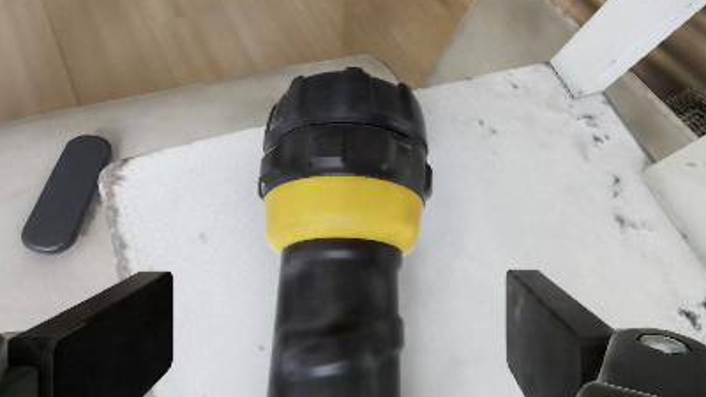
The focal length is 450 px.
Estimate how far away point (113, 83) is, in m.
0.987
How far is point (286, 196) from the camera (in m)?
0.152
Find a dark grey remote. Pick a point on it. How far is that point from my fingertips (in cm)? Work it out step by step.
Where the fingertips would meet: at (341, 303), depth ≈ 10.8 cm
Dark grey remote: at (62, 186), depth ≈ 38.9 cm
Ahead = object depth − fingertip depth = 38.9 − 10.8 = 28.1 cm
Right of the fingertips ≈ -26.2 cm
Down from the fingertips ≈ -0.2 cm
Distance = √(ahead² + right² + down²) = √(28.1² + (-26.2)² + (-0.2)²) = 38.4 cm
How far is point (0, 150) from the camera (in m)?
0.414
